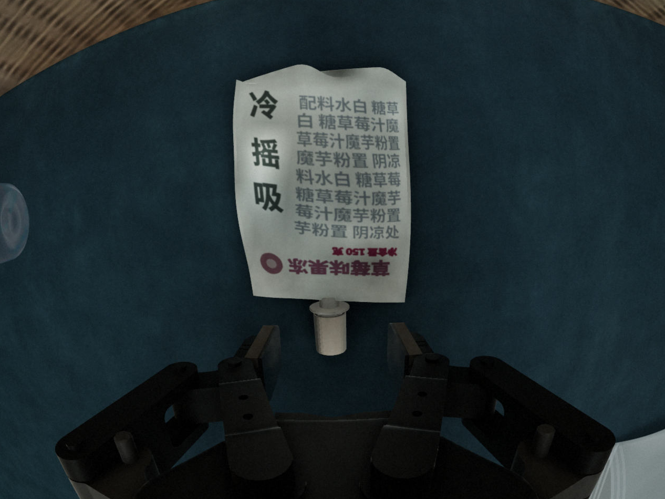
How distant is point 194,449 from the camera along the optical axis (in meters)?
0.20

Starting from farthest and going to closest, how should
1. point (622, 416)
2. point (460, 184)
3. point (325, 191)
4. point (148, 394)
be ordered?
point (622, 416), point (460, 184), point (325, 191), point (148, 394)

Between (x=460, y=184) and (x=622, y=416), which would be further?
(x=622, y=416)

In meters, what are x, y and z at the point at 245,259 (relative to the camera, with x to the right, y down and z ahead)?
(-0.045, 0.005, 0.175)

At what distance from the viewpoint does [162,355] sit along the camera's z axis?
0.607ft

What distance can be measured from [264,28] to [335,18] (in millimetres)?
39

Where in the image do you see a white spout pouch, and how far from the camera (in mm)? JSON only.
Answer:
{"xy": [318, 135], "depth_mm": 144}

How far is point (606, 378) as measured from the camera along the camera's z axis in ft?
0.61

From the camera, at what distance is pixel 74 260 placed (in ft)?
0.58

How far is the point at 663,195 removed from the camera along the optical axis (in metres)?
0.17

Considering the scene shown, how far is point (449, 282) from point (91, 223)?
212 mm

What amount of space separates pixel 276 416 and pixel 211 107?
0.499ft

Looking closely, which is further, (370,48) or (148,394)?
(370,48)

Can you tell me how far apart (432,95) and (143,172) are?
162 millimetres

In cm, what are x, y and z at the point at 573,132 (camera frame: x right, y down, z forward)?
(14.4, -7.0, 16.2)

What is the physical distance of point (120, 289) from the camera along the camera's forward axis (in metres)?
0.18

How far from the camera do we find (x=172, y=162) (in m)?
0.17

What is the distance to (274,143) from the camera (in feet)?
0.48
